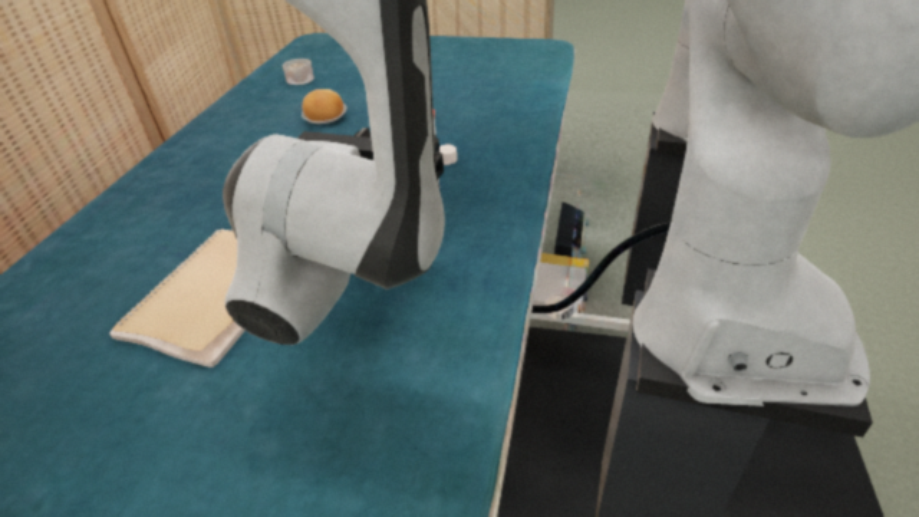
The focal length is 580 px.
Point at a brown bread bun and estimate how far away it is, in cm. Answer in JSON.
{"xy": [320, 99], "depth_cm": 106.6}
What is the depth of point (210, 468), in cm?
53.8
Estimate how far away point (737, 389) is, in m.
0.550
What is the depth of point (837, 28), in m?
0.315
